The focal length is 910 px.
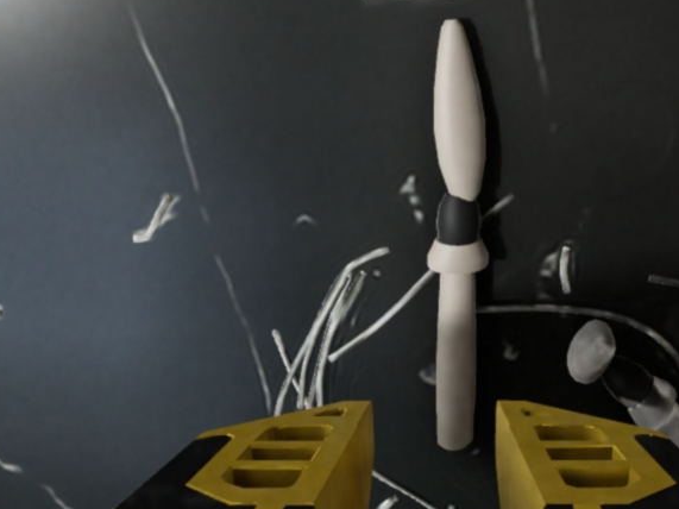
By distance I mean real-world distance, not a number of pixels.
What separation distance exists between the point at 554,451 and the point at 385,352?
7.6 centimetres

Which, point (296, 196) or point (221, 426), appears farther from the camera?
point (221, 426)

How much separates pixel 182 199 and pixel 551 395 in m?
0.096

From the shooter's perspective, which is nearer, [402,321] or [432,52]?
[432,52]

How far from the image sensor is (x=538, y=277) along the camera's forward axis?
202mm

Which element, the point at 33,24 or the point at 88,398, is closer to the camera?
the point at 33,24

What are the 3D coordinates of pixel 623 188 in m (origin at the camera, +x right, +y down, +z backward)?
(0.061, -0.014, -0.192)

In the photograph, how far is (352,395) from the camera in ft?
0.720

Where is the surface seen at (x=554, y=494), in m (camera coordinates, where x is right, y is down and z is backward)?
(0.028, 0.032, -0.119)

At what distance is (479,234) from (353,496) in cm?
6.9

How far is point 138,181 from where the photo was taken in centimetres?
20.4

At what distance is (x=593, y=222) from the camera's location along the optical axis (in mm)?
196

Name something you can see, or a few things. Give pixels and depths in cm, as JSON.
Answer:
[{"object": "white strand", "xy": [333, 294], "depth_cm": 20.8}, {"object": "slim beige stick", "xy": [459, 219], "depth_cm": 18.9}]

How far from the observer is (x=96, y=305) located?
0.218m

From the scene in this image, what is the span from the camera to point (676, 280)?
19.8 cm

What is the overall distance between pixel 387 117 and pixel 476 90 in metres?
0.020

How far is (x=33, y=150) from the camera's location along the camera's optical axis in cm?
20.4

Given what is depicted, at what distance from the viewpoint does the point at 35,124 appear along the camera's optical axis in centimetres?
20.2
